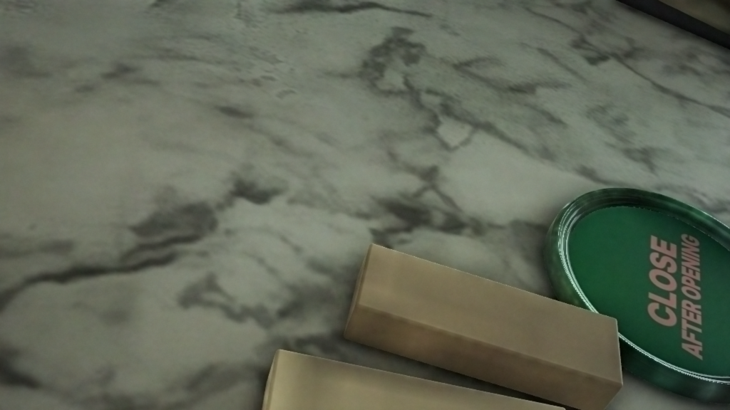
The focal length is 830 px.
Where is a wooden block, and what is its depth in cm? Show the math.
Position in the image: (560, 342)
Edges: (354, 289), (621, 371)
Span in pixels = √((621 − 354)² + (371 − 289)²) = 279 px
Physical span ≈ 7.6 cm
Distance = focal length × physical span / span in pixels = 830 × 7.6 / 279 = 22.6 cm
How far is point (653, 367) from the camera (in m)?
0.242
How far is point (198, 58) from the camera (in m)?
0.307
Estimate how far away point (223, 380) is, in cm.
21.0
